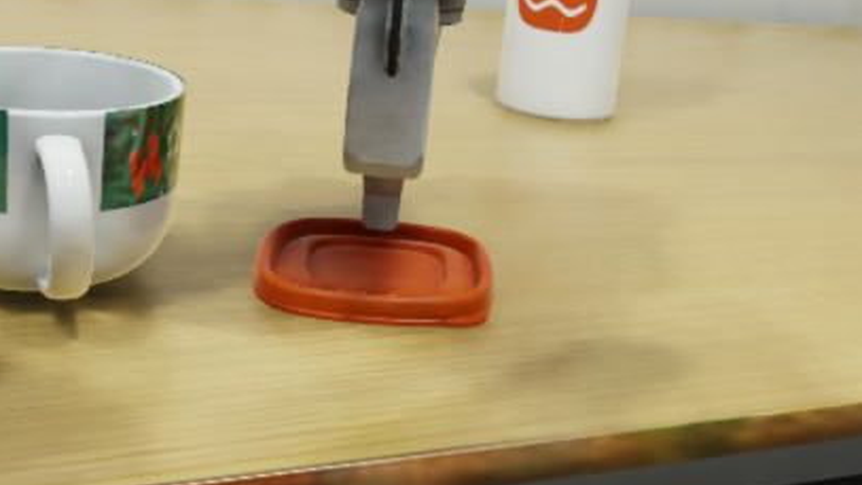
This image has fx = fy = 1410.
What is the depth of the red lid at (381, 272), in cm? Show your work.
Physical size ≈ 10.9 cm
Edges: (256, 262), (493, 282)
Size in the image = √((493 - 256)² + (282 - 262)²) = 238 px
Distance = focal length × physical size / size in the image = 1410 × 10.9 / 238 = 64.6 cm
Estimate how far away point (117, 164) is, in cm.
59.0
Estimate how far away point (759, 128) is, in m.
1.124
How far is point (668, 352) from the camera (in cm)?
65.2
